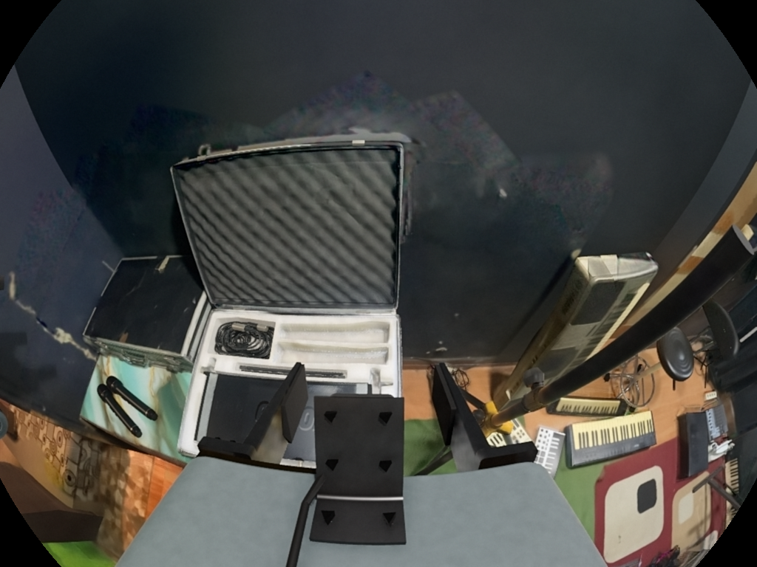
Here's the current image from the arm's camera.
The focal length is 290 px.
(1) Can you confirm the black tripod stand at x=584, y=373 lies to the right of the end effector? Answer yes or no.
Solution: yes
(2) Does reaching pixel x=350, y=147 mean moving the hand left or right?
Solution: left
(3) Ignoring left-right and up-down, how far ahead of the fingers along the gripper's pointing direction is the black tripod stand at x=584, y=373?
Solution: ~6.6 in
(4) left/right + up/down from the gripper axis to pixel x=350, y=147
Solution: 1.8 in left, then 9.8 in up
